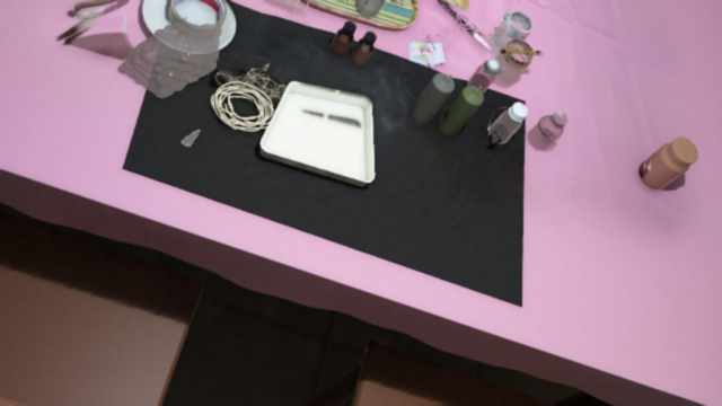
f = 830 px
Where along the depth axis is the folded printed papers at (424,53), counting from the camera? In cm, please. I'd estimate 145 cm.
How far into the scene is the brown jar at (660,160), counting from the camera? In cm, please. 145 cm or so.
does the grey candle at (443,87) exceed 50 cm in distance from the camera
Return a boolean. True
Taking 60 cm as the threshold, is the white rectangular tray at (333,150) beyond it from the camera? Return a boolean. True
